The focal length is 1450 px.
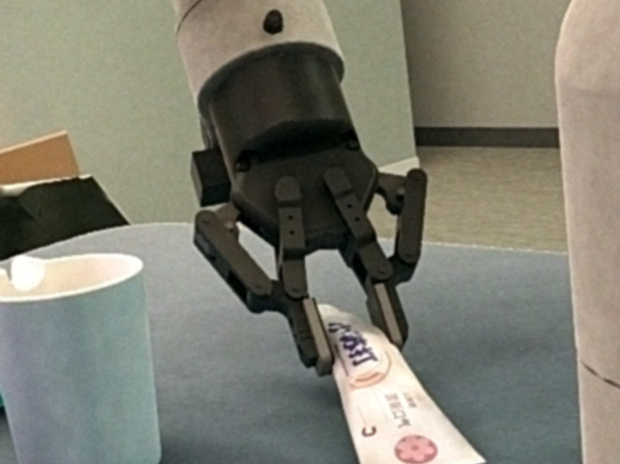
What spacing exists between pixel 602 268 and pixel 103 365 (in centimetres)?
38.5

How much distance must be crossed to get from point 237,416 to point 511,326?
19.2 cm

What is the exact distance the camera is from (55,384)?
2.165 feet

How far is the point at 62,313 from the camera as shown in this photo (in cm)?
65.1

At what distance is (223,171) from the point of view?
2.830 ft

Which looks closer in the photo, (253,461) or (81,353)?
(81,353)

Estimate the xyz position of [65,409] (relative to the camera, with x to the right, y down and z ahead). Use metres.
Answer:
(-0.112, 0.082, 0.663)

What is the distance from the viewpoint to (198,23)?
81.5 cm

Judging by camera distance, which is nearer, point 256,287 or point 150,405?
point 150,405

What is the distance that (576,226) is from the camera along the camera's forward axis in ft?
1.071

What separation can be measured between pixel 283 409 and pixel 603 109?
0.488 metres

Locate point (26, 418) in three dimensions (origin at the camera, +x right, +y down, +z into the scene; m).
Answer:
(-0.132, 0.087, 0.671)

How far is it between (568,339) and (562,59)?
1.717 feet

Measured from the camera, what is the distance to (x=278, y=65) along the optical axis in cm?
79.4

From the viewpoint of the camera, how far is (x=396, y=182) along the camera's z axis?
80.5 centimetres

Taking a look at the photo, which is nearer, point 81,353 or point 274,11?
point 81,353

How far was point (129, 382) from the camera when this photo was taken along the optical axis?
67.4cm
